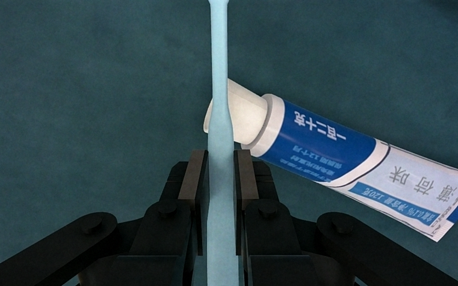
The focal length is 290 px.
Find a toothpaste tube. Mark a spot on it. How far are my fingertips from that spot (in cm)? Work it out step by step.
Where the fingertips would meet: pixel (221, 178), depth ≈ 11.7 cm
Toothpaste tube: pixel (398, 185), depth ≈ 18.0 cm
Ahead = object depth − fingertip depth = 18.0 − 11.7 = 6.3 cm
Right of the fingertips ≈ 10.7 cm
Down from the fingertips ≈ 1.2 cm
Total distance = √(ahead² + right² + down²) = √(6.3² + 10.7² + 1.2²) = 12.5 cm
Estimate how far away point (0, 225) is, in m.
0.220
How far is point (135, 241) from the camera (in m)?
0.069
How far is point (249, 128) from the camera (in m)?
0.148
